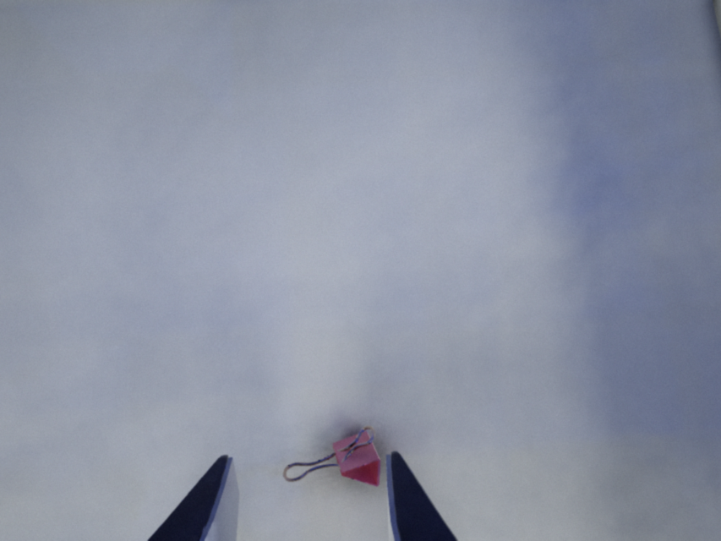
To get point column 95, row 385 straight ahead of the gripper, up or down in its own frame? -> down
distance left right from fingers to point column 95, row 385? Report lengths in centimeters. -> left: 6.3
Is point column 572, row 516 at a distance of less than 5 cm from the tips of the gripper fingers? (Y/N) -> N.
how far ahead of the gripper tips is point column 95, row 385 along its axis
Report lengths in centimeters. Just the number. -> 5.6
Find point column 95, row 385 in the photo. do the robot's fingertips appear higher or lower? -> Lower.
